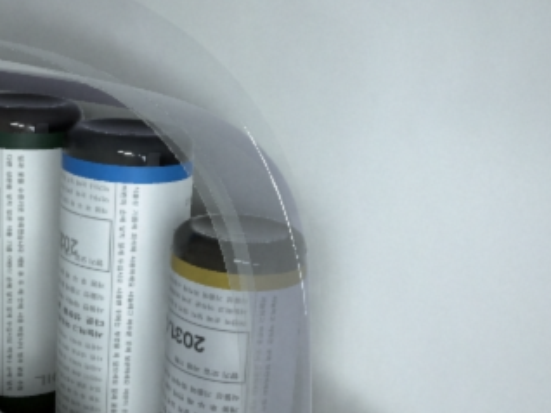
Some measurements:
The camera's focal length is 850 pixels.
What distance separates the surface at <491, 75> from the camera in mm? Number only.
141
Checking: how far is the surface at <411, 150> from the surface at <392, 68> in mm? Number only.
14
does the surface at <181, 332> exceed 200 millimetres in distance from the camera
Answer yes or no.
no
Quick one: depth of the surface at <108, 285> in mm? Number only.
147
